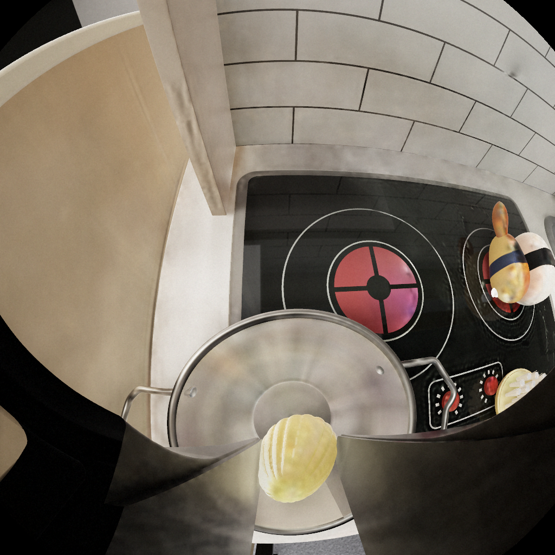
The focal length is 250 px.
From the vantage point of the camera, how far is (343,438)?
0.234 ft

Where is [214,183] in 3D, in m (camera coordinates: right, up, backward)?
(-0.034, 0.051, -0.124)

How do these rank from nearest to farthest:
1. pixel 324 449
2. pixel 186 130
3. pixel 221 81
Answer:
1. pixel 324 449
2. pixel 186 130
3. pixel 221 81

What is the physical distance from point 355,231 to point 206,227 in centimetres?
9.2

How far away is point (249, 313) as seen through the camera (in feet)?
0.407

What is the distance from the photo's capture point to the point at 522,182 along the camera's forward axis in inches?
7.04

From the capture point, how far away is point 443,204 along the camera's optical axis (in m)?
0.152

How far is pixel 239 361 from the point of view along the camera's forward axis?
10.6cm

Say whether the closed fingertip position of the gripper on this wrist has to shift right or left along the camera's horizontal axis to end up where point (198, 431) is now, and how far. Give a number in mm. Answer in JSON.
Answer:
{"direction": "left", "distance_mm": 42}

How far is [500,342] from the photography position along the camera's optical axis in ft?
0.370

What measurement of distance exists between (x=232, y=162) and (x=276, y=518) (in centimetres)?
21.0

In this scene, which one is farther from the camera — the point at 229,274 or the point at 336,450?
the point at 229,274

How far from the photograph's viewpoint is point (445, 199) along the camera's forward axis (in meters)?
0.154

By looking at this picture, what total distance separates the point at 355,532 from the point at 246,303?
0.149m

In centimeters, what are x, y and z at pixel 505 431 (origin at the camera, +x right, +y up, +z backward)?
(2.7, -1.8, -1.6)

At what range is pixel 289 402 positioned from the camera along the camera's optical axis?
0.107 m

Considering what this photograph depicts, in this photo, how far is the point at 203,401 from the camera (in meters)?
0.095

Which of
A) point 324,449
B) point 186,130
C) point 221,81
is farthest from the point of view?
point 221,81

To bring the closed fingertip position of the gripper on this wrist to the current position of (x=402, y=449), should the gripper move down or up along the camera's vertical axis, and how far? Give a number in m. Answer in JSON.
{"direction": "up", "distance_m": 0.032}

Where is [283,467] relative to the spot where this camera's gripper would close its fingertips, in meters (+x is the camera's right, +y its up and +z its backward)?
(-0.006, 0.011, 0.024)

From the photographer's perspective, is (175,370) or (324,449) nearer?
(324,449)

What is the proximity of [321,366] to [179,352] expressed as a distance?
0.074 m

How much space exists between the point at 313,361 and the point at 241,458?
0.240ft

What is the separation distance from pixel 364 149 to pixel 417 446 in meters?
0.205

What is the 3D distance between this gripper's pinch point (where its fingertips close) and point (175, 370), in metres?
0.073

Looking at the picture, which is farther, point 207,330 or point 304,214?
point 304,214

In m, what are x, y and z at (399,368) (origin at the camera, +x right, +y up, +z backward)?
(0.047, -0.035, -0.083)
